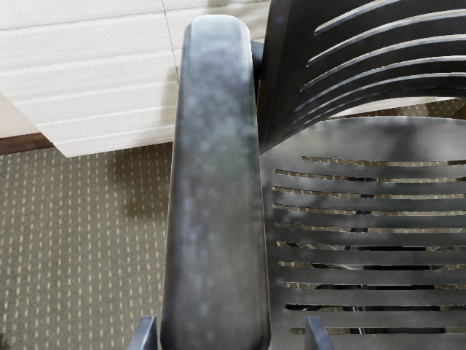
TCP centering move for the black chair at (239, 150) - Right 0.005 m, up 0.086 m.
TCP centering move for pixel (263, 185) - Right 0.043 m, up 0.015 m.
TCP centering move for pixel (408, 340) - Right 0.214 m, down 0.160 m.
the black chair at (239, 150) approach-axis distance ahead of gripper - 0.039 m.
